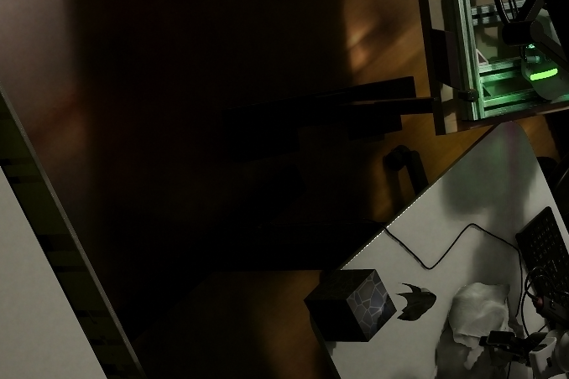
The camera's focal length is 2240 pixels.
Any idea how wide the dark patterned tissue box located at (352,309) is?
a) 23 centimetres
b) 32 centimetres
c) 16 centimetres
c

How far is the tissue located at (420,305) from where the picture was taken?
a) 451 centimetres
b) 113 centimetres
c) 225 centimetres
a

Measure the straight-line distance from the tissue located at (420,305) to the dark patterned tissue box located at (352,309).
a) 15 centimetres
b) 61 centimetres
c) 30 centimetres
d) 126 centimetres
a

